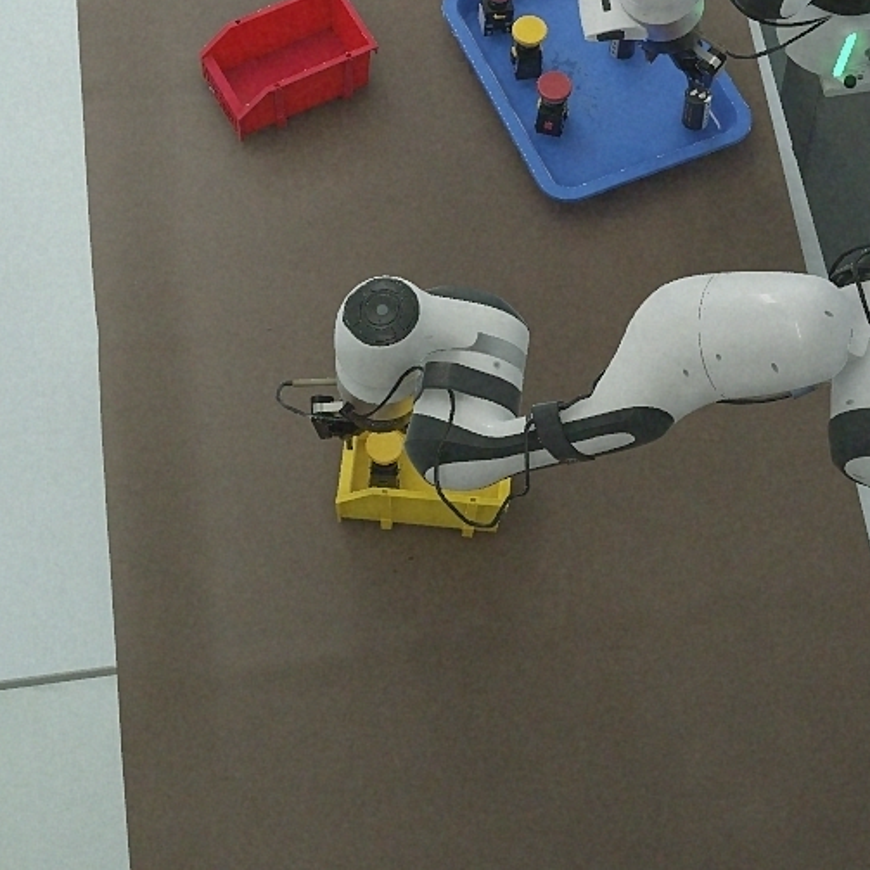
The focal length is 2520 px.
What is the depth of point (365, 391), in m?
2.378
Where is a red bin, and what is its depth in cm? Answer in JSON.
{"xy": [260, 76], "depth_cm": 296.2}
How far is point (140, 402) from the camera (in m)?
2.742
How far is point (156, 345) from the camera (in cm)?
278.1
